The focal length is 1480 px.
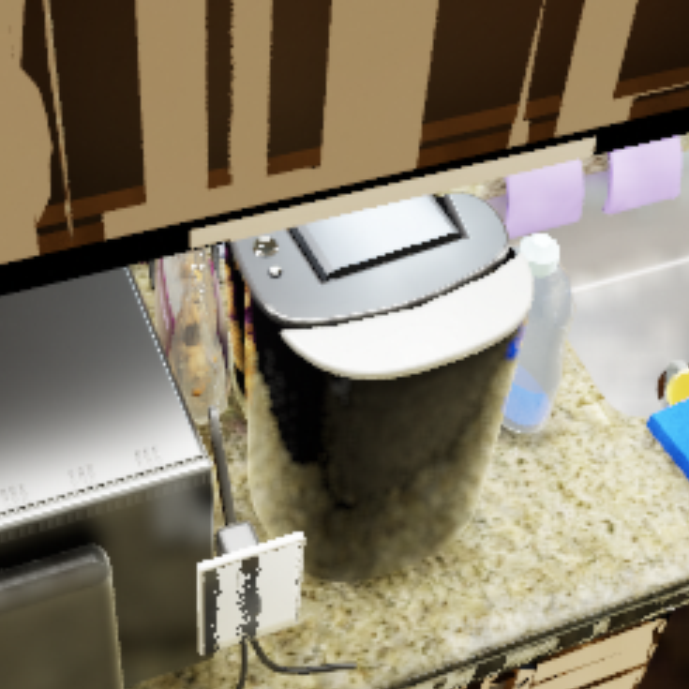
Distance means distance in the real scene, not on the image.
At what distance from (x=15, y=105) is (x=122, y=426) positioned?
432 millimetres

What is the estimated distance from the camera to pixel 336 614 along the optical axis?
1271 mm

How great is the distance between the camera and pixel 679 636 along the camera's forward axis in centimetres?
157.1

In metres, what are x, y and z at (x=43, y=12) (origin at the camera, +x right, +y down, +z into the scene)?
(-0.123, -0.136, 0.611)

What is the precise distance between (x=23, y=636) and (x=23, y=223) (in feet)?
1.414

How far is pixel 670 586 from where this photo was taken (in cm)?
130.7

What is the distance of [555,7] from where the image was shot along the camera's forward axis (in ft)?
2.359

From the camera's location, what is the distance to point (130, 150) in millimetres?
686

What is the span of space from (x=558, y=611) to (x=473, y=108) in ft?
2.133

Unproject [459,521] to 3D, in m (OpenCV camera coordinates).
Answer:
(0.100, 0.154, 1.289)

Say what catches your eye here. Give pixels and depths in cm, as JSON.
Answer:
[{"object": "coffee maker", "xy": [322, 428], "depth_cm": 111.5}]

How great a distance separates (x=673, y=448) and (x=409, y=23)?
31.51 inches

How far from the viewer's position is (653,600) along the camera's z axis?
1.302 metres

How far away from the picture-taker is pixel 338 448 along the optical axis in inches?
44.39

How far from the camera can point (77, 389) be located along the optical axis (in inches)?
41.23
